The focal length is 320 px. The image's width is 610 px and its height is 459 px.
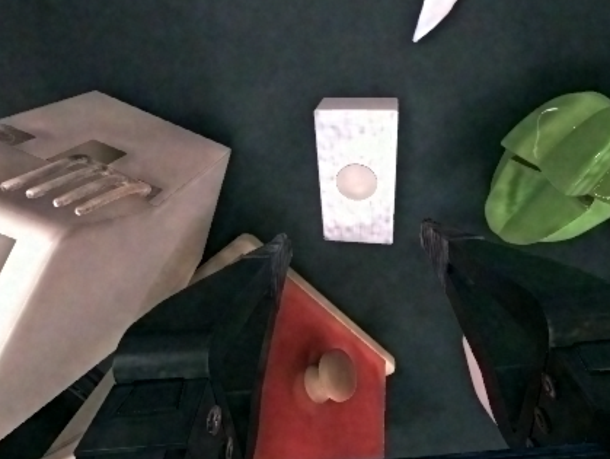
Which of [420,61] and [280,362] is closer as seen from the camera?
[420,61]

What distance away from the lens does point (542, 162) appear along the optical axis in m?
0.109

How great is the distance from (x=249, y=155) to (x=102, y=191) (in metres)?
0.077

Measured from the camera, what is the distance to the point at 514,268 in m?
0.084

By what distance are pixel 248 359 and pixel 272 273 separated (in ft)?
0.092

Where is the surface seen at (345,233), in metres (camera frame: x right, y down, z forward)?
(0.024, -0.001, 0.170)

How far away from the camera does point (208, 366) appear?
0.077 metres

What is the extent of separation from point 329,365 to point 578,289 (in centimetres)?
12.9

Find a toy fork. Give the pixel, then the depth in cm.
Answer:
(124,179), 10.7 cm

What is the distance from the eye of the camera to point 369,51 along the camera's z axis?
0.424 ft

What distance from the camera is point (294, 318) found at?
20.3 centimetres

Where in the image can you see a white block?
(370, 166)

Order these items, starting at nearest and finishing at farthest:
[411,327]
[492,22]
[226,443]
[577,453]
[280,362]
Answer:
[577,453]
[226,443]
[492,22]
[280,362]
[411,327]

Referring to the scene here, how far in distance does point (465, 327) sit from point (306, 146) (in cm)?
10.9

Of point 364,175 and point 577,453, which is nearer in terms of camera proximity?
point 577,453

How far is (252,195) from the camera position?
0.196 m

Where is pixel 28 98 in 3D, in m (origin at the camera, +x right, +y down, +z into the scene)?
(-0.152, -0.078, 0.192)

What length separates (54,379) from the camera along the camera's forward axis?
0.124 m

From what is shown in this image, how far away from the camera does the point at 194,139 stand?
167 mm
